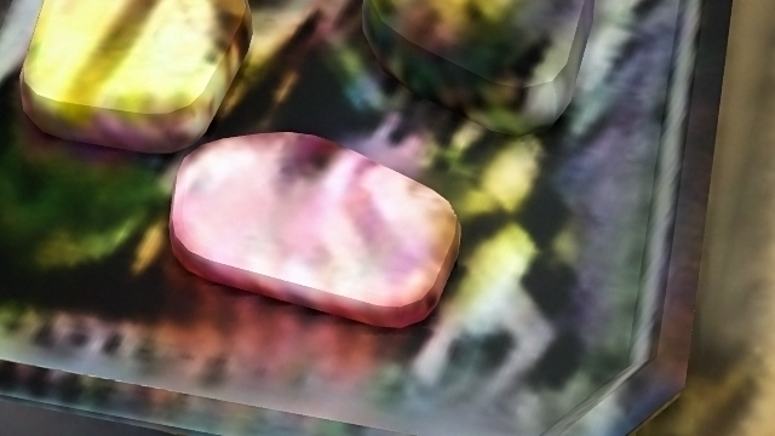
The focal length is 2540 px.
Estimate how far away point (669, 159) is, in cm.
93.1
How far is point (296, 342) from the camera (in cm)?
88.0
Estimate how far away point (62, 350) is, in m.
0.878
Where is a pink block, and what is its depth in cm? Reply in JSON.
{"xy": [281, 225], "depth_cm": 90.3}
